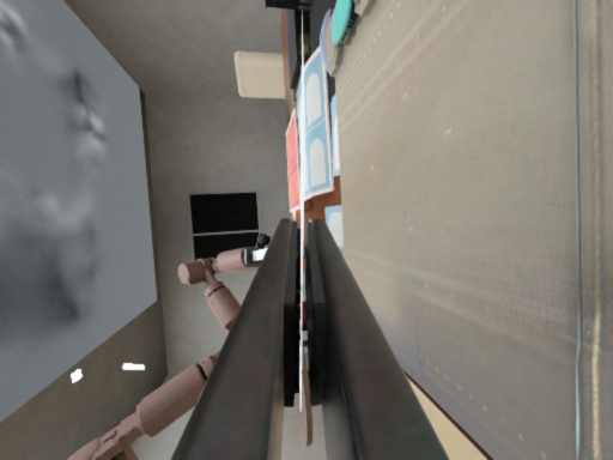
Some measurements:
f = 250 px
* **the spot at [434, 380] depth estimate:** 19 cm.
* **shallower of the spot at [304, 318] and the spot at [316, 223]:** The spot at [316, 223].
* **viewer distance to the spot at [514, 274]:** 12 cm.
